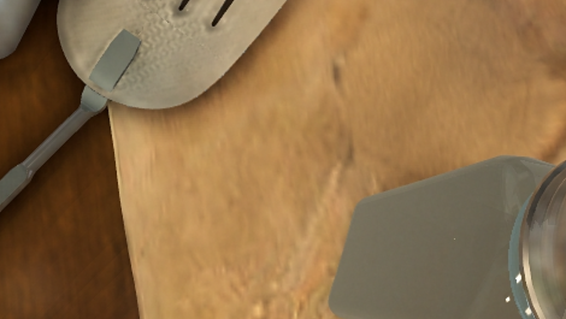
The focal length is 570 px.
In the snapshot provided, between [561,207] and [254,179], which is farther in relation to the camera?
[254,179]

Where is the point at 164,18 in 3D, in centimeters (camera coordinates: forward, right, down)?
(18.9, -3.9, -4.6)

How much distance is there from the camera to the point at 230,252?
0.186 m

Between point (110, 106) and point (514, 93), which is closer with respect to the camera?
point (110, 106)

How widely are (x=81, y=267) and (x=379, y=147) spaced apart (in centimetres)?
11.1

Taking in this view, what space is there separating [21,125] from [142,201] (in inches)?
1.83

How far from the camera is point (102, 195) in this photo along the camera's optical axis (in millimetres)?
193

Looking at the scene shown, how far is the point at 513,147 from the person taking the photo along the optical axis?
8.64 inches

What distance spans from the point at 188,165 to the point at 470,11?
0.129 m

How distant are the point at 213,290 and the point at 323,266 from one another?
0.037m

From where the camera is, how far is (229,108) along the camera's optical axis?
20.0cm

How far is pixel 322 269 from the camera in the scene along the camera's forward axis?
19.2cm

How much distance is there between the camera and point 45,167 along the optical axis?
0.626 ft

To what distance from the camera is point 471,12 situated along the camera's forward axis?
22.9 centimetres

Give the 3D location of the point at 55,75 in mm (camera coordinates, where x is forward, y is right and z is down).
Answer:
(197, -76, -28)

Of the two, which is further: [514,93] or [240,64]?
[514,93]

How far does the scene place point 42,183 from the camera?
19.0cm

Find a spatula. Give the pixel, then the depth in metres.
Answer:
(140,55), 0.190 metres
